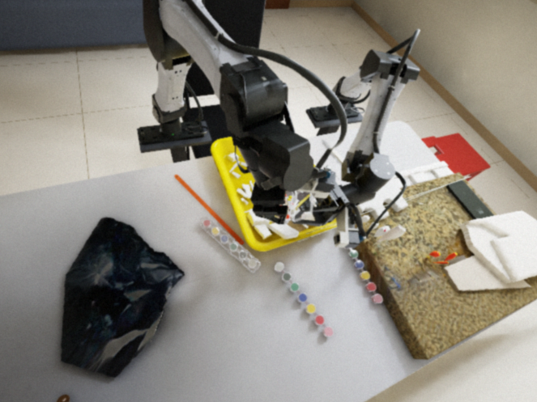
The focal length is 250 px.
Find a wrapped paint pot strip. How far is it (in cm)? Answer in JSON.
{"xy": [221, 236], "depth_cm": 65.3}
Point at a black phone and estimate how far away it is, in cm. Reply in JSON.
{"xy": [461, 190], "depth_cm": 81.4}
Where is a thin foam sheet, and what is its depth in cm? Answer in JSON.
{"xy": [472, 266], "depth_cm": 67.9}
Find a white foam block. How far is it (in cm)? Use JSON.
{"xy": [515, 249], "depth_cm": 68.3}
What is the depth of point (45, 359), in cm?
49.9
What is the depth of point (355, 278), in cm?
67.8
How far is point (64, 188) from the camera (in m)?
0.682
